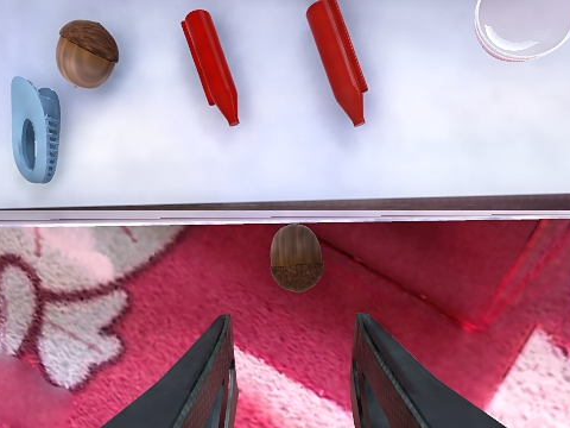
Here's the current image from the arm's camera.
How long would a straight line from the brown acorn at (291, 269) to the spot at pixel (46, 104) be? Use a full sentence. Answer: Between the brown acorn at (291, 269) and the spot at pixel (46, 104), the distance is 10.9 cm.
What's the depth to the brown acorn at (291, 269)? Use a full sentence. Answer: The brown acorn at (291, 269) sits 10.7 cm from the camera.
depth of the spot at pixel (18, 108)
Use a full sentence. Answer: From the look of it, the spot at pixel (18, 108) is 12.5 cm from the camera.
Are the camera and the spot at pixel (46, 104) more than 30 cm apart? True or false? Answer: False.
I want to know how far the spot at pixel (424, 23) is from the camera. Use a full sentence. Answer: The scene depth at the spot at pixel (424, 23) is 11.6 cm.
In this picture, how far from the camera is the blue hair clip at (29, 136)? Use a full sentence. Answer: The camera sees the blue hair clip at (29, 136) at a depth of 13.2 cm.
